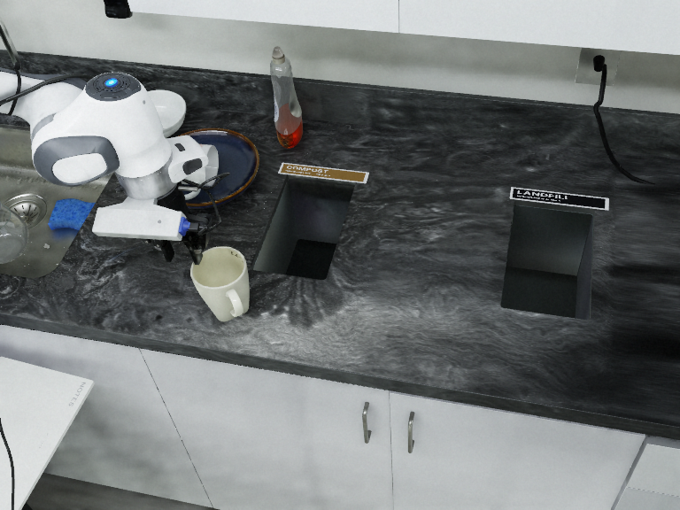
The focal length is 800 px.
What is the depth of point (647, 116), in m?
1.515
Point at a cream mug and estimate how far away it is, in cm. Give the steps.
Pixel: (230, 293)
Endpoints: (200, 294), (247, 270)
Apparent size = √((247 - 200)² + (294 - 270)²) = 53 px
Actual size ≈ 8.8 cm
Distance from the camera = focal length · actual size / apparent size = 800 · 8.8 / 53 = 132.8 cm
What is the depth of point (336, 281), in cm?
142.8
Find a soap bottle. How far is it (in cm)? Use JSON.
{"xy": [289, 119], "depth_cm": 161.1}
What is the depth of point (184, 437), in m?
1.674
